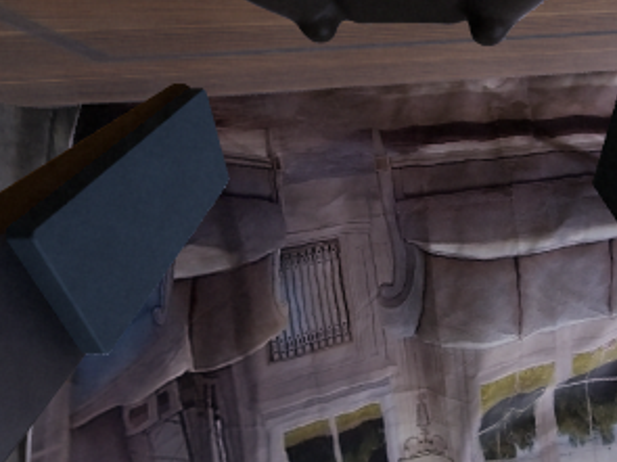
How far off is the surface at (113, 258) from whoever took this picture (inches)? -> 2.5 in
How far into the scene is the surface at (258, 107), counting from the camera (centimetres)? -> 71.0 cm
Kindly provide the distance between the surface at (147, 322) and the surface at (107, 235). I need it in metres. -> 0.741 m
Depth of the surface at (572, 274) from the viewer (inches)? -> 26.2 in
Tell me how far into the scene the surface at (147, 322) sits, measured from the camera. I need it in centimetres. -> 76.3 cm
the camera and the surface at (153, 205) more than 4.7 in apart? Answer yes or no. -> no
